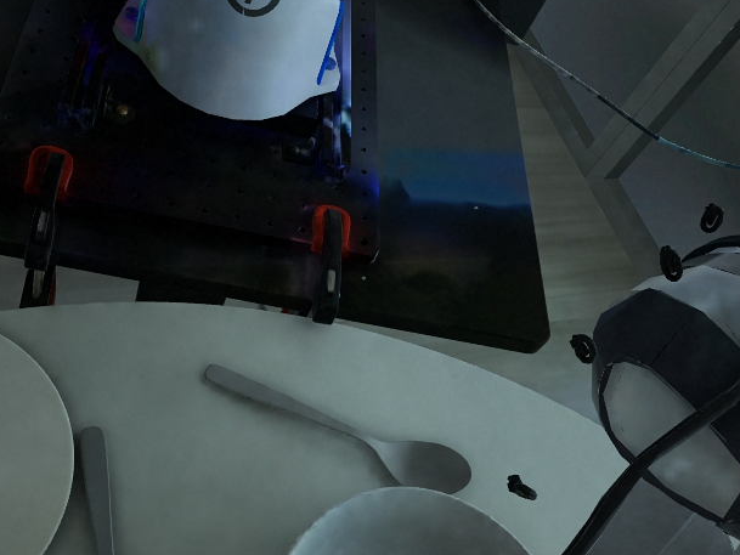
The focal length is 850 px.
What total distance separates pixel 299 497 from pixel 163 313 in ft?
0.509

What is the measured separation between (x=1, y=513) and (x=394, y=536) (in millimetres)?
225

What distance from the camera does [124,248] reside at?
1.998ft

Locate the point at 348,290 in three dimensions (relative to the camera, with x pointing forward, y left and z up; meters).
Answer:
(0.654, 0.017, -0.010)

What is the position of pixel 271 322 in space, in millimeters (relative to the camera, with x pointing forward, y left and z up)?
(601, 70, -32)

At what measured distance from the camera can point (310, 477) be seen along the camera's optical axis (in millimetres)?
544

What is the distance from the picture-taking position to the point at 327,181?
0.695 meters

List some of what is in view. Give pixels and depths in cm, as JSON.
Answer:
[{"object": "silver spoon", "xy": [414, 465], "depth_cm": 57.1}]

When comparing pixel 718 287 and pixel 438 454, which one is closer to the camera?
pixel 718 287

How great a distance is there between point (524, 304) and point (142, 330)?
1.029 feet

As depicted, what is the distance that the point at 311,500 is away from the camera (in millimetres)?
535

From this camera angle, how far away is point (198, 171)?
65.6 centimetres

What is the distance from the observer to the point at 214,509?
512 millimetres

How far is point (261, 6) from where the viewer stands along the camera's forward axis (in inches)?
23.32

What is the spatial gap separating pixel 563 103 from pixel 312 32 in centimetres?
156.3

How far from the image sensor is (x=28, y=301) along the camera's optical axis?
60.0 cm

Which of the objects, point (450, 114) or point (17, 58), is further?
point (450, 114)

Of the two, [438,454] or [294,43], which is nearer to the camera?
[438,454]
